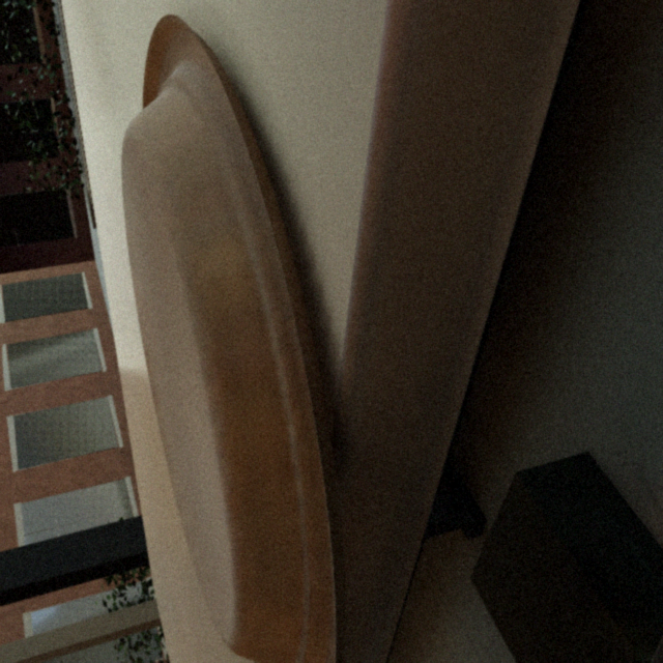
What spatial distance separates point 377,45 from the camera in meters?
0.10

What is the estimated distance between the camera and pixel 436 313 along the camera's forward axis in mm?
137

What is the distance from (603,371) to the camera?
1.22 m

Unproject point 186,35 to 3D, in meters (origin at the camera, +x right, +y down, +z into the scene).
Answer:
(-0.041, -0.085, 0.210)

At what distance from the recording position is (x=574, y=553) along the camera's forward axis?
114.2 centimetres

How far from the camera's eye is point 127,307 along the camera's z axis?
700mm

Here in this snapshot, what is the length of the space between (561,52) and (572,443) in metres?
1.31

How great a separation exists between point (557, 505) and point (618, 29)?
2.417 ft

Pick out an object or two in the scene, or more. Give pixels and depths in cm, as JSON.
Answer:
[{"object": "light brown plate", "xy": [218, 217], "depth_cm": 17.1}]

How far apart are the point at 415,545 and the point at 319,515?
0.05 metres

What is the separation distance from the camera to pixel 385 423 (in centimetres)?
15.5

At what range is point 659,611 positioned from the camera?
1083 millimetres

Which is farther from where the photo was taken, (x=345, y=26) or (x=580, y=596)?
(x=580, y=596)

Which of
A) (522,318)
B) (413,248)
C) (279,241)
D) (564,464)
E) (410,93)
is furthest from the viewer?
(522,318)

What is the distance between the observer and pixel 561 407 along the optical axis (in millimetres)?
1345

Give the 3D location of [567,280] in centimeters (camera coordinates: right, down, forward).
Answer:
(40.6, -8.8, 126.3)

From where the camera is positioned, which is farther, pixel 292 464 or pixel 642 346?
pixel 642 346

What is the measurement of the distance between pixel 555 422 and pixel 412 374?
1299 millimetres
